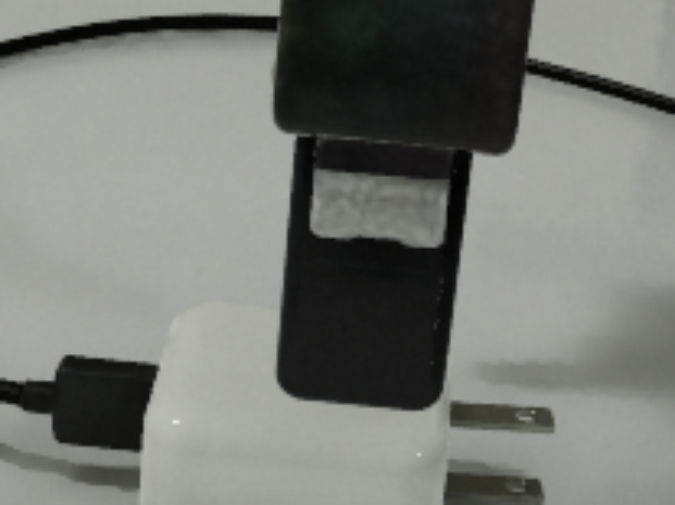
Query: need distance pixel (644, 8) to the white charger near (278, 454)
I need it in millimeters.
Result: 314 mm
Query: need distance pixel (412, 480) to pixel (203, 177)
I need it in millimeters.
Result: 167 mm
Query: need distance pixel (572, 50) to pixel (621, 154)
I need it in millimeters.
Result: 69 mm
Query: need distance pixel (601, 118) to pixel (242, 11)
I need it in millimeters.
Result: 106 mm
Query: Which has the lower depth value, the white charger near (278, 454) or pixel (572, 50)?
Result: the white charger near (278, 454)
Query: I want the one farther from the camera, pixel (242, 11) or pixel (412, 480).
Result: pixel (242, 11)
